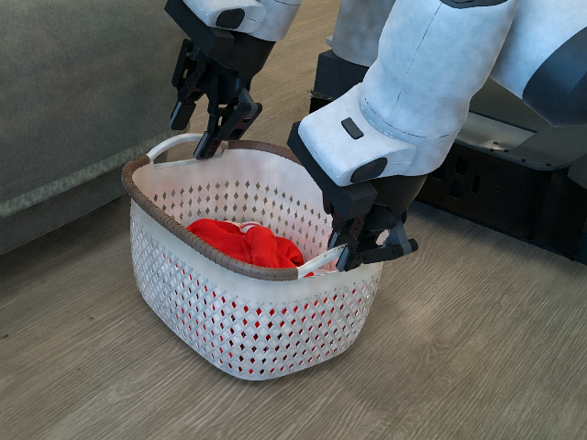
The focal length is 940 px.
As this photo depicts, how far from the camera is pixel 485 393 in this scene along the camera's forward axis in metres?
1.005

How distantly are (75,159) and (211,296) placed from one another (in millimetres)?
258

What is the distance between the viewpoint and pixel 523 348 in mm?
1094

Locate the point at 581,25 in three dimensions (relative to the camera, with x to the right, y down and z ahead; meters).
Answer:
(0.217, -0.147, 0.706)

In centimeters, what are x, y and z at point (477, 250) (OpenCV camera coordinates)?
(25.6, 4.3, 130.4)

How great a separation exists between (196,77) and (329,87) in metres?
0.549

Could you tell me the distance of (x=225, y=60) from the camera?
3.326 feet

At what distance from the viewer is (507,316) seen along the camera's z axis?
1.154 meters

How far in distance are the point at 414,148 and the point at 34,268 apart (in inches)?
22.17

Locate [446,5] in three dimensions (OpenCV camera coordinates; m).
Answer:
(0.106, -0.149, 0.647)

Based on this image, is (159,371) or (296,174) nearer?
(159,371)

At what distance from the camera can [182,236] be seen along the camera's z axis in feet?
3.000

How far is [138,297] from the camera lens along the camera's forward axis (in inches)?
42.66

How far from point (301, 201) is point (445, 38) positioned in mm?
486

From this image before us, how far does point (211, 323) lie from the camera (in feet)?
3.085

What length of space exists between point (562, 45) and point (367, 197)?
187 mm

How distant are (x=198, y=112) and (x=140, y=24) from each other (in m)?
0.540

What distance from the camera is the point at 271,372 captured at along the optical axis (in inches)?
37.89

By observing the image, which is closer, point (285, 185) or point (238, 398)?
point (238, 398)

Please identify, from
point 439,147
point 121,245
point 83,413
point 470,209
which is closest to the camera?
point 439,147

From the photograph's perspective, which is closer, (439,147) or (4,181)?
(439,147)

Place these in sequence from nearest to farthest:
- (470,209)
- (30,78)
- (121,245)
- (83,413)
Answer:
(83,413) < (30,78) < (121,245) < (470,209)

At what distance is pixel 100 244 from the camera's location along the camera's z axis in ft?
3.877
